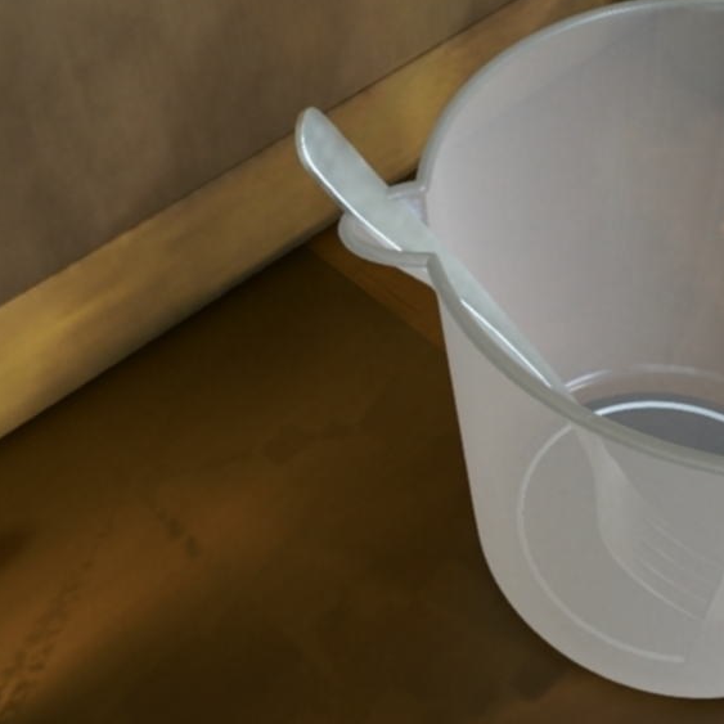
What's the length of the vector from the surface at column 116, row 5 to the surface at column 488, row 566? Use inches.
About 6.9 inches.

How far into the scene is the surface at column 287, row 309, counting from the camera? Use inches.
About 14.9 inches.

How far into the scene is the surface at column 116, row 5, counting from the camera? Use inches.
About 11.8 inches.

Looking at this photo, is the surface at column 85, row 345 or the surface at column 270, row 704 farther from where the picture was taken?
The surface at column 85, row 345.

Find the distance between the surface at column 18, row 323 and the camera. Use inches.
About 13.1 inches.

